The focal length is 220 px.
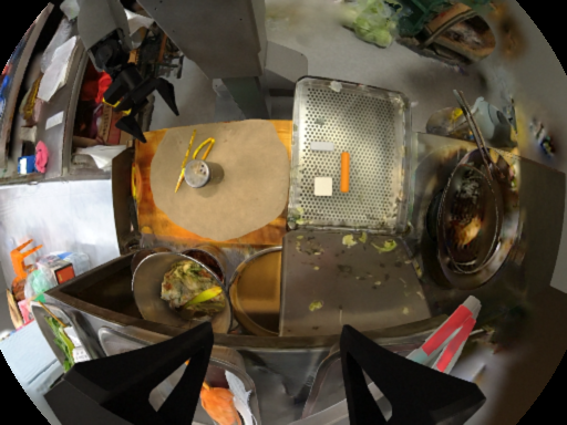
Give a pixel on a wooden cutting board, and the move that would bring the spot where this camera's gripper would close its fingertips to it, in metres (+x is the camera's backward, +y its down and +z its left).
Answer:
[143,157], offset (-0.454, -0.232, 0.425)

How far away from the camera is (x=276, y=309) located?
1.751 ft

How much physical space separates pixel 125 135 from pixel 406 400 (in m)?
1.580

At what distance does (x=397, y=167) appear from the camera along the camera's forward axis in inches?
19.65

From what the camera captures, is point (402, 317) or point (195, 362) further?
point (402, 317)

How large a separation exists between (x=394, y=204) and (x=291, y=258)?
0.305 metres

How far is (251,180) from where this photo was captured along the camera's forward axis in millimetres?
556

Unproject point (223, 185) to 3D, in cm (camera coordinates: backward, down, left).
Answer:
(-56.0, -7.2, 16.1)

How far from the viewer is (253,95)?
2.297 ft

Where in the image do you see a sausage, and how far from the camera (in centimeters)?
[347,165], 48.9 centimeters

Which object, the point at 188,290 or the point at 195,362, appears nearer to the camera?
the point at 195,362

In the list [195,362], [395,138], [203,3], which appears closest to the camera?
[195,362]

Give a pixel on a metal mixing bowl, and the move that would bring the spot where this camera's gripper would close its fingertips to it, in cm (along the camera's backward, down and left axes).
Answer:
(152,263), offset (-37.4, 6.8, 33.1)

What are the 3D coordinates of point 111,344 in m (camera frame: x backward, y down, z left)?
(-0.178, 0.170, 0.221)

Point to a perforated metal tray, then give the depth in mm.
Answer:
(356, 113), 487 mm

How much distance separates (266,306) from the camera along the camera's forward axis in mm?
536

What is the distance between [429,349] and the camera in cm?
15.1

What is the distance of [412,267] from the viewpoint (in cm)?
41.0

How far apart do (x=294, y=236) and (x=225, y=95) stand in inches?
36.24

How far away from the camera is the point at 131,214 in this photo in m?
0.567

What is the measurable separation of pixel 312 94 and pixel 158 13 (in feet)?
1.301
